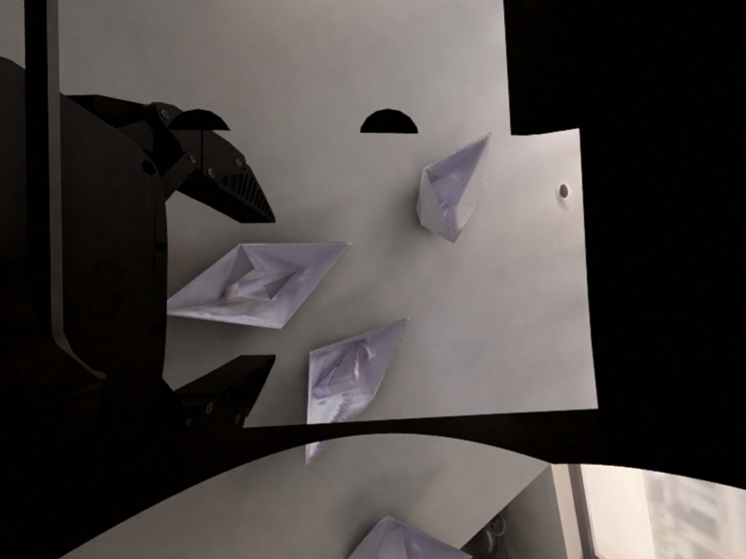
From the jaws, how far left or right is the pale lavender paper boat at (218, 295)? [cm]
left by 6.4
From the jaws, how far left or right is pixel (347, 406)? [cm]
right by 6.0
From the jaws, how far left or right is pixel (323, 365)? [cm]
right by 3.0
